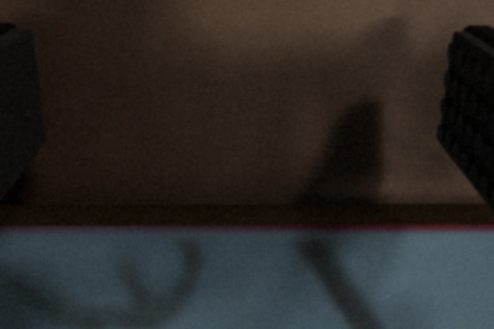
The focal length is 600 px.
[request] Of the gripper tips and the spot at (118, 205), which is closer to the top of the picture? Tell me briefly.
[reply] The gripper tips are nearer the top of the picture than the spot at (118, 205).
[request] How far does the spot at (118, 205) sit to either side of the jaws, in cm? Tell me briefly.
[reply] Maybe 2.8 cm left.
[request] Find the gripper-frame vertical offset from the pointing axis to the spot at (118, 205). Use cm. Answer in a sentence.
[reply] The spot at (118, 205) is 3.5 cm down.
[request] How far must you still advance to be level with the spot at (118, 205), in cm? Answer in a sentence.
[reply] The spot at (118, 205) is 1.2 cm ahead.
